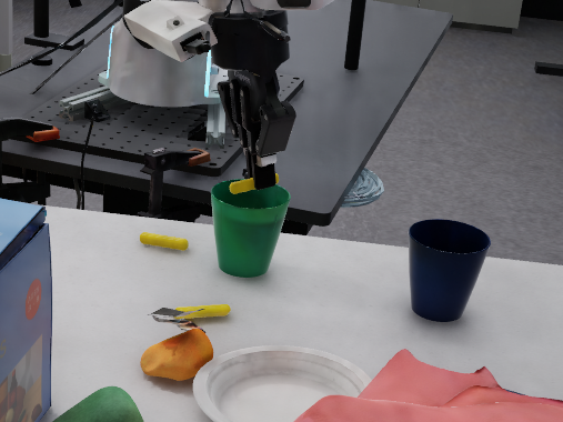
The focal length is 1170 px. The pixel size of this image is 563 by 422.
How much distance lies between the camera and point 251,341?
1068 millimetres

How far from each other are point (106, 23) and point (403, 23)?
0.62 metres

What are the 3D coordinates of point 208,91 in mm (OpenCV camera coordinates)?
(-103, -167, 1651)

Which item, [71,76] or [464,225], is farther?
[71,76]

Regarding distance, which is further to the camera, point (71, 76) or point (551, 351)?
point (71, 76)

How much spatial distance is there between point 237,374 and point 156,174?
21.33 inches

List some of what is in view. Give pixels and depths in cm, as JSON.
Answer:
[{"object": "blue cup", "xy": [442, 287], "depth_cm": 110.8}, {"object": "orange toy fruit", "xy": [158, 362], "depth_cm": 98.4}, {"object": "green cup", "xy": [237, 238], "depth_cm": 115.6}]

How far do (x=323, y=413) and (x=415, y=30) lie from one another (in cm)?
163.8

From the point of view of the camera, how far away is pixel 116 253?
1.21 m

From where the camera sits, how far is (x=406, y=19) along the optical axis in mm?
2450

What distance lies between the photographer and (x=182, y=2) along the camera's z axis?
1.09 metres

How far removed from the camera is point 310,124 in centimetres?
177.5

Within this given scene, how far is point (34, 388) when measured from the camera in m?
0.90

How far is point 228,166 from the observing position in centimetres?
157.8

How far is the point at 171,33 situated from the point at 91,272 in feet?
0.92

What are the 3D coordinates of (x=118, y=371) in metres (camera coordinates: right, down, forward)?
(-0.139, 0.137, 1.003)

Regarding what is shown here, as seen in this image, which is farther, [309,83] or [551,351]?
[309,83]

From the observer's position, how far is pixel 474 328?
1.13 m
